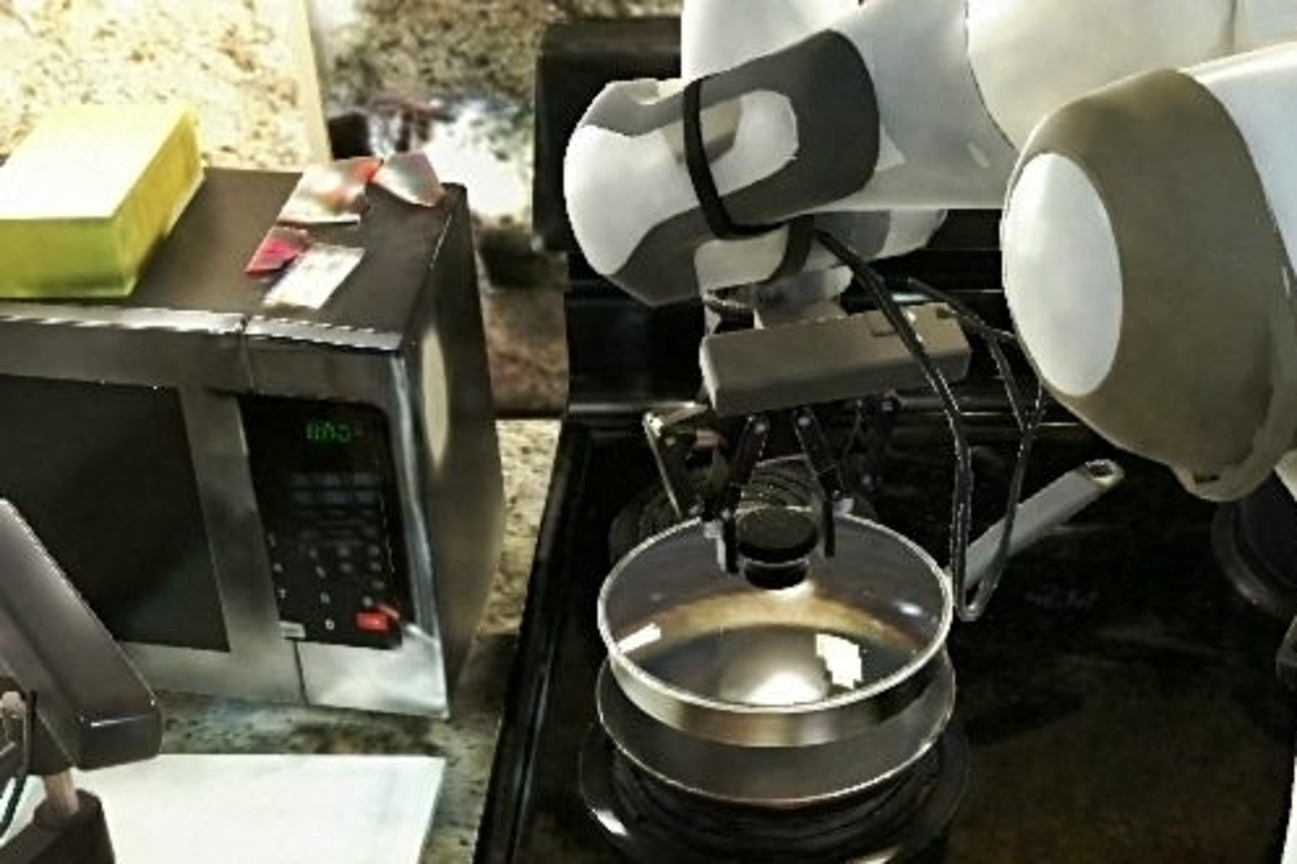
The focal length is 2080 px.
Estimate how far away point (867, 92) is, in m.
0.746
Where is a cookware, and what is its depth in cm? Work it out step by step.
Pixel: (737, 638)
Edge pixels: (600, 626), (949, 626)
Span in the image = 949 − 600 = 349 px
Physical span ≈ 19.9 cm
Depth = focal length × physical span / span in the image = 2080 × 19.9 / 349 = 118.6 cm
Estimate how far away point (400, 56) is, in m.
1.540
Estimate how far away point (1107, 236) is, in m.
0.553
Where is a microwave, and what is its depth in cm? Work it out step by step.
Pixel: (160, 463)
Edge pixels: (254, 170), (254, 698)
Span in the image = 698 − 170 = 528 px
Physical span ≈ 35.5 cm
Depth = focal length × physical span / span in the image = 2080 × 35.5 / 528 = 139.8 cm
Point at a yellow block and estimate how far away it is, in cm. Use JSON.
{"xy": [116, 178], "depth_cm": 128.0}
